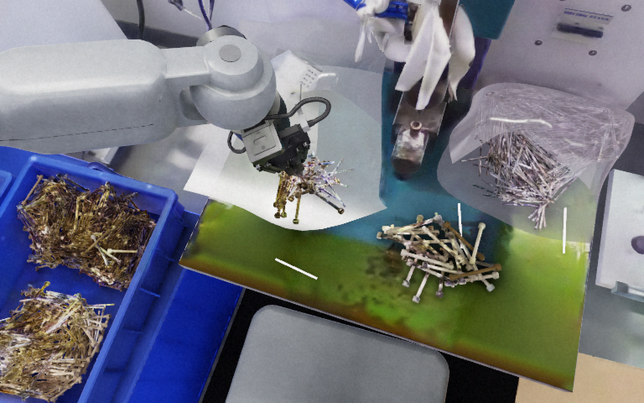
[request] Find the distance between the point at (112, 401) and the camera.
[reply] 1.007m
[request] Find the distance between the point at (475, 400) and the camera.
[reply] 1.377m
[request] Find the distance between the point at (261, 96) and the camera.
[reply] 0.462m
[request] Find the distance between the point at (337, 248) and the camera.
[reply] 0.745m
